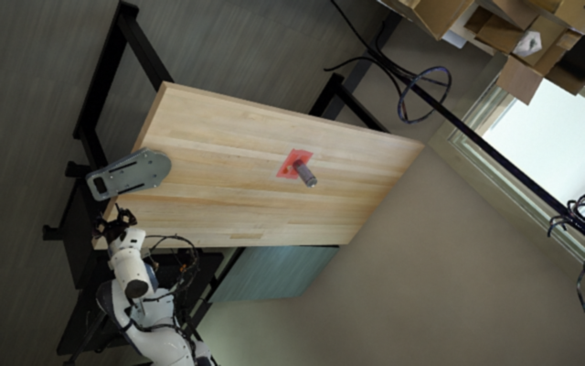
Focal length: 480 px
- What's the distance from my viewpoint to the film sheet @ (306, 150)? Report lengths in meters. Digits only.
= 2.08
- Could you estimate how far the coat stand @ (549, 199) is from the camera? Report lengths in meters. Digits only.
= 1.83
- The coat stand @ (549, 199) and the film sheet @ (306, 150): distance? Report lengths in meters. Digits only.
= 0.98
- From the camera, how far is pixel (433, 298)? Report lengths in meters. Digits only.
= 2.44
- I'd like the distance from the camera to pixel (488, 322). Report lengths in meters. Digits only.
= 2.23
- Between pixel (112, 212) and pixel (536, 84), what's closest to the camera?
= pixel (112, 212)
